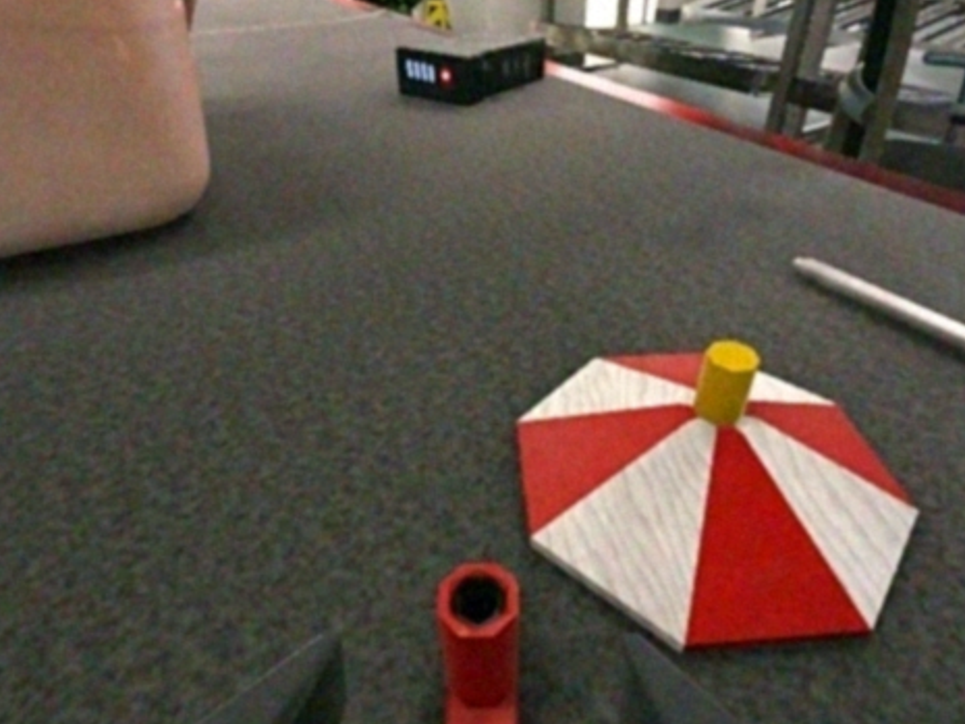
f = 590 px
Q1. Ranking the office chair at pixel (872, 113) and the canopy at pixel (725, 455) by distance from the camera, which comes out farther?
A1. the office chair

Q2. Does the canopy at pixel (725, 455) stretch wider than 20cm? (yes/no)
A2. no

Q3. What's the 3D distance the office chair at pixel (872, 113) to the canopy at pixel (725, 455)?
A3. 145.7cm

